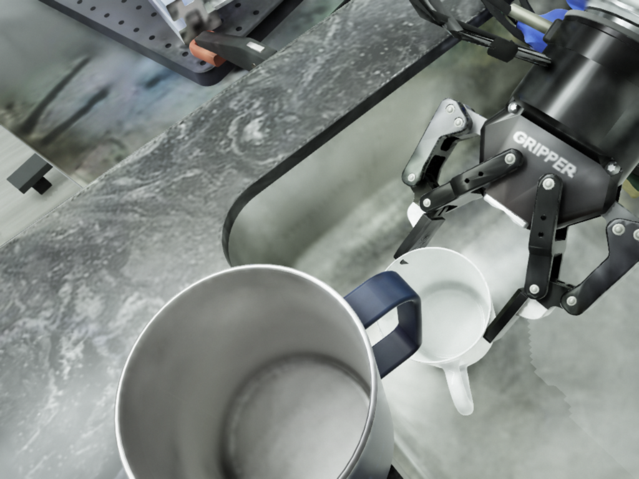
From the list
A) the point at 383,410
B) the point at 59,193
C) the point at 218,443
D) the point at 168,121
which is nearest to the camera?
the point at 383,410

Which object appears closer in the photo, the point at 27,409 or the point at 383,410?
the point at 383,410

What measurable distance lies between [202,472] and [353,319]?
102 millimetres

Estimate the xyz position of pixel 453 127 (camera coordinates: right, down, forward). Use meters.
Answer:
(0.080, -0.067, 0.322)

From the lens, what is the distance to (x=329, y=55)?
38.5cm

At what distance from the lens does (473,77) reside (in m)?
0.439

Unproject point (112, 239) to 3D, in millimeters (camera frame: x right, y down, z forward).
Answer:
(-131, 0, 341)

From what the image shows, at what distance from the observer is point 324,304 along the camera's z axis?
0.651ft

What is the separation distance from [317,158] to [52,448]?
237 millimetres

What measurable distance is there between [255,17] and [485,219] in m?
0.291

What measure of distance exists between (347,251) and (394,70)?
162 mm

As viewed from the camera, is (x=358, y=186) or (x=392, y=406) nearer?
(x=392, y=406)

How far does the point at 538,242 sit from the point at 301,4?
0.375 metres

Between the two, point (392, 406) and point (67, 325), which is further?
point (392, 406)

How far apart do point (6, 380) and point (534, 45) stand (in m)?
0.396

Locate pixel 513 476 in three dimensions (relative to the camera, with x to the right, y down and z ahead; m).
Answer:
(0.132, 0.162, 0.366)

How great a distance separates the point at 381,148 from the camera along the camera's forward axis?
0.420 metres

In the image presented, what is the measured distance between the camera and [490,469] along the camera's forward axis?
371 millimetres

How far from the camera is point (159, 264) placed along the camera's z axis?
0.325 metres

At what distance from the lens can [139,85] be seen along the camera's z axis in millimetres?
531

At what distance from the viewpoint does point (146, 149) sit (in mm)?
374

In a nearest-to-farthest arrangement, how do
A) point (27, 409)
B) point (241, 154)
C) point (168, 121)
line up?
point (27, 409) → point (241, 154) → point (168, 121)

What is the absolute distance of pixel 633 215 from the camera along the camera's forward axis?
274 mm
